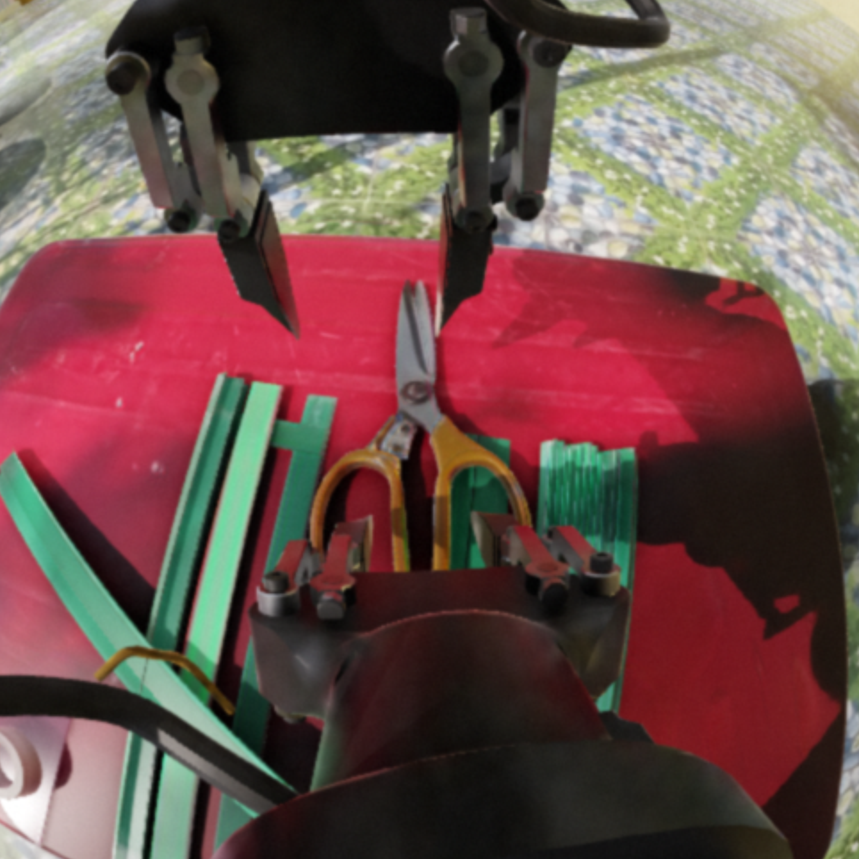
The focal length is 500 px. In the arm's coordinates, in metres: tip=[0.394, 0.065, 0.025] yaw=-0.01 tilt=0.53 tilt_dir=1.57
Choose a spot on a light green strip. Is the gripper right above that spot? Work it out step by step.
Light green strip: at (232, 523)
Going straight down, the gripper lands at: (421, 527)
Error right in the image ≈ -0.093 m
Error up in the image ≈ 0.001 m
Image right, in the arm's axes = (cos(yaw), sin(yaw)) = (cos(-0.01), sin(-0.01)) = (1.000, -0.010)
Image up, in the arm's axes = (-sin(yaw), cos(yaw)) = (0.010, 1.000)
Move = error right · image right + error up · image up = -0.093 · (1.000, -0.010) + 0.001 · (0.010, 1.000) = (-0.093, 0.002) m
Goal = tip + move = (0.394, 0.065) + (-0.093, 0.002) = (0.301, 0.067) m
Distance to move = √((-0.093)² + 0.002²) = 0.093 m
Lined up (within 0.02 m)? 0.093 ≥ 0.02, so no
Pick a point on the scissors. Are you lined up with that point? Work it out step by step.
Scissors: at (417, 401)
Going straight down, the gripper lands at: (421, 527)
Error right in the image ≈ 0.001 m
Error up in the image ≈ 0.064 m
Image right, in the arm's axes = (cos(yaw), sin(yaw)) = (cos(-0.01), sin(-0.01)) = (1.000, -0.010)
Image up, in the arm's axes = (-sin(yaw), cos(yaw)) = (0.010, 1.000)
Move = error right · image right + error up · image up = 0.001 · (1.000, -0.010) + 0.064 · (0.010, 1.000) = (0.002, 0.064) m
Goal = tip + move = (0.394, 0.065) + (0.002, 0.064) = (0.396, 0.129) m
Distance to move = √(0.002² + 0.064²) = 0.064 m
Lined up (within 0.02 m)? 0.064 ≥ 0.02, so no
